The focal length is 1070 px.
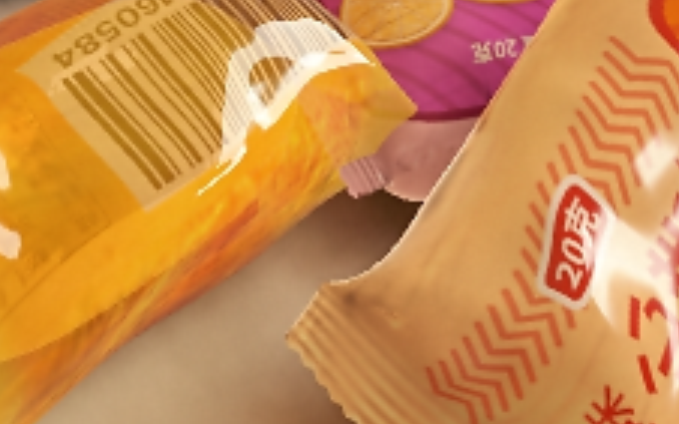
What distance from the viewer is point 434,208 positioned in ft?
0.433

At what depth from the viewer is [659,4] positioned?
13.4cm

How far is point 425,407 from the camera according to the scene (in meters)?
0.126

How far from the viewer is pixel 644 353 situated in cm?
12.2

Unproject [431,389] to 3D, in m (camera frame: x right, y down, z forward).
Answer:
(0.010, 0.020, 0.126)

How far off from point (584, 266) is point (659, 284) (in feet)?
0.038

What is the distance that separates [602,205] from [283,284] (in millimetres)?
58

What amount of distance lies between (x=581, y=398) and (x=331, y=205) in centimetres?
7.1

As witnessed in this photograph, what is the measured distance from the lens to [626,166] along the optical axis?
12.6 cm

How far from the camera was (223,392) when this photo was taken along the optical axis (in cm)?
15.1

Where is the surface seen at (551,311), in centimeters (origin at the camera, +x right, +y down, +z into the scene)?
(2.2, 1.1, 11.8)

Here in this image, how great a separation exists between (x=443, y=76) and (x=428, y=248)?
1.83 inches

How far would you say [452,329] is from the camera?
0.392 feet

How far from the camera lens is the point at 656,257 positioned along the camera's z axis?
12.7cm
